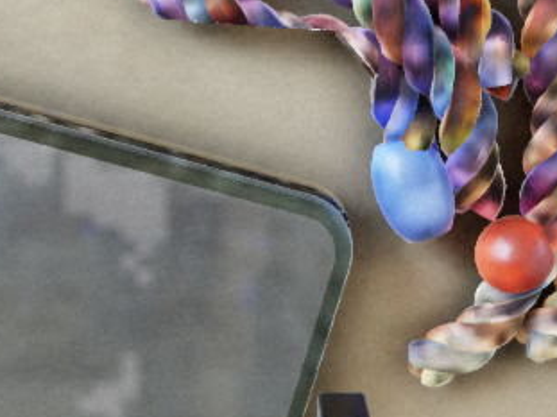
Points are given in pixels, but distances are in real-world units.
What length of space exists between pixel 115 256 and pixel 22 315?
0.021 m

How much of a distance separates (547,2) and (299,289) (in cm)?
7.1

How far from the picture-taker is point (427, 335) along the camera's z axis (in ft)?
0.749

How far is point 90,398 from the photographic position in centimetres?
21.3

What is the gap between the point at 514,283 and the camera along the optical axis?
0.699 ft

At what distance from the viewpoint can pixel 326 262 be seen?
208 millimetres

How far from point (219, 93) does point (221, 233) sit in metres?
0.031

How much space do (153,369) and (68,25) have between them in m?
0.069

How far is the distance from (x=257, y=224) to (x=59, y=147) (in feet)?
0.128

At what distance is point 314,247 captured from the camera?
0.208 metres

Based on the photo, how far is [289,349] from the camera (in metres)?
0.212

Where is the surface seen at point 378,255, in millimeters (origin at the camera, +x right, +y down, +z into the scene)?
(21, 10, 228)

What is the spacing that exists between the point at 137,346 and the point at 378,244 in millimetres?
54

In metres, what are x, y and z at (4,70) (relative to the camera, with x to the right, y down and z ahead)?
(-0.054, -0.027, 0.218)

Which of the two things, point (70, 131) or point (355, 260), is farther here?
point (355, 260)

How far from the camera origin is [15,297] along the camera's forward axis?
208mm

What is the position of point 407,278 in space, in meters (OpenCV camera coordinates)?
(0.027, 0.015, 0.229)

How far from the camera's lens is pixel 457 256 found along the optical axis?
22.8 centimetres

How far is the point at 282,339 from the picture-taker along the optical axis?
0.694ft
